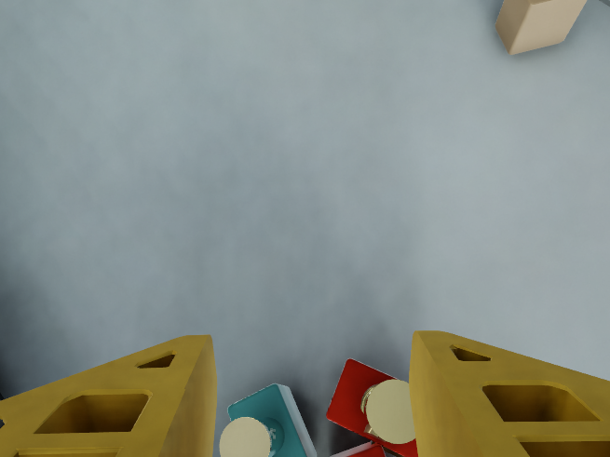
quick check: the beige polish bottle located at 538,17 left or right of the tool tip Right, I think.
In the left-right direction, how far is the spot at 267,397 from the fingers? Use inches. 0.5 inches left or so.
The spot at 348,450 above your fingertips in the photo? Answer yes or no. No.
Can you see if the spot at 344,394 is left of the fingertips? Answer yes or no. no
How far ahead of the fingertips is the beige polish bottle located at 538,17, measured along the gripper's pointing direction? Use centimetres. Approximately 19.6 centimetres.
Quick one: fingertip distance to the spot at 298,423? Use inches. About 5.0 inches from the spot at 298,423.
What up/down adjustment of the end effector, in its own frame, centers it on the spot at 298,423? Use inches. You'd move 4.2 inches down.
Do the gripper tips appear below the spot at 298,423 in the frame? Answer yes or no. No.
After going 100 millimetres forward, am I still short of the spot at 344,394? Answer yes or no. no
